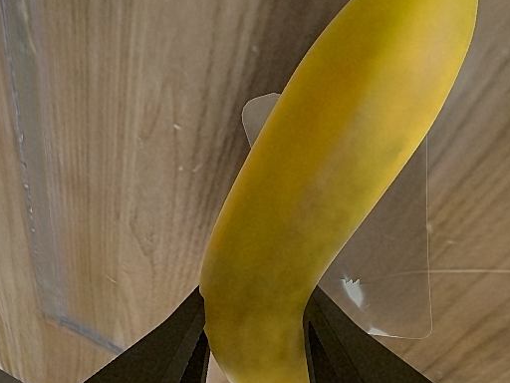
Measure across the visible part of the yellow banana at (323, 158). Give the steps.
Actual size ≈ 3.0 cm
Endpoints: (260, 133), (390, 184)
Apparent size = √((390 − 260)² + (184 − 133)²) = 140 px
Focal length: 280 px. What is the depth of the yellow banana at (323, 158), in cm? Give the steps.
Distance = focal length × actual size ÷ apparent size = 280 × 3.0 ÷ 140 = 6.0 cm
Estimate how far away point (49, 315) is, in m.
0.29
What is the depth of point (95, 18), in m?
0.13
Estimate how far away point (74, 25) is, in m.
0.14
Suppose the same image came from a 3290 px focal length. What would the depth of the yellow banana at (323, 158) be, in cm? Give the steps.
Distance = focal length × actual size ÷ apparent size = 3290 × 3.0 ÷ 140 = 70.5 cm
